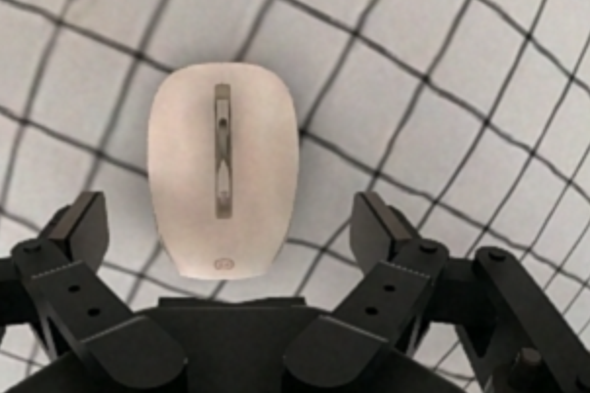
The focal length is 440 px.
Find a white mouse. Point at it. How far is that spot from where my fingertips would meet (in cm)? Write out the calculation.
Where the fingertips would meet: at (229, 210), depth ≈ 15.6 cm
White mouse: at (196, 153), depth ≈ 16.1 cm
Forward = object depth - fingertip depth = 16.1 - 15.6 = 0.5 cm
Right of the fingertips ≈ -1.2 cm
Down from the fingertips ≈ -2.0 cm
Total distance = sqrt(forward^2 + right^2 + down^2) = sqrt(0.5^2 + (-1.2)^2 + (-2.0)^2) = 2.4 cm
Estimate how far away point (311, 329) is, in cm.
6.8
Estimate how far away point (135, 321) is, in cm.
6.9
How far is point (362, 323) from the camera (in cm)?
7.2
